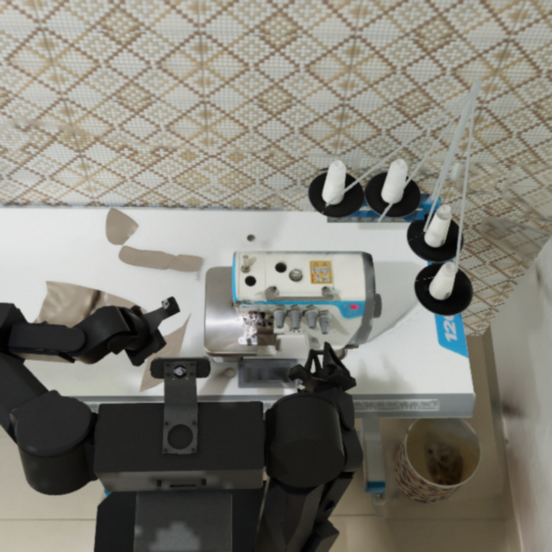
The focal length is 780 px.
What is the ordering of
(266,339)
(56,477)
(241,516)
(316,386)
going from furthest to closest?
(241,516)
(266,339)
(316,386)
(56,477)

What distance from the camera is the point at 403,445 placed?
90.98 inches

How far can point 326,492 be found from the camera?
4.654 ft

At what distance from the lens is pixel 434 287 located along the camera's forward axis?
1.698m

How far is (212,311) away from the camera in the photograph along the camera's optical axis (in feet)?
5.681

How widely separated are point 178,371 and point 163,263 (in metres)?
0.722

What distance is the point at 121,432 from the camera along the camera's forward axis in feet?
3.963

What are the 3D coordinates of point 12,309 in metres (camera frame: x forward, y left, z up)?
(1.409, 0.478, -0.060)

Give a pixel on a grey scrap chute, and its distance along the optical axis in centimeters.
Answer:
[268,375], 190.2 centimeters

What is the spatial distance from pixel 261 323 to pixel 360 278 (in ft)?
0.774

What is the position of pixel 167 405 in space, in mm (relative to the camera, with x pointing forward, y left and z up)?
(1228, 171, -205)

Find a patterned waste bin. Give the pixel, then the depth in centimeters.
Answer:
(421,462), 248.4 centimeters

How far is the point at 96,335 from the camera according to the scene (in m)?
1.367

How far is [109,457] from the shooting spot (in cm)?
118.8

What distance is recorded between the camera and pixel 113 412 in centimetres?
122.3

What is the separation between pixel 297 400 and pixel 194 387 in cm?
17.3

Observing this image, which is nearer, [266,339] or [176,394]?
[176,394]

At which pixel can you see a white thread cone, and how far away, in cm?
(442,284), 166.4 cm

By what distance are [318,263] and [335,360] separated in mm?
220

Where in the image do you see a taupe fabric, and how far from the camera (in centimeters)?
(118, 224), 194.8 centimeters

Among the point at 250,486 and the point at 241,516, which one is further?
the point at 241,516
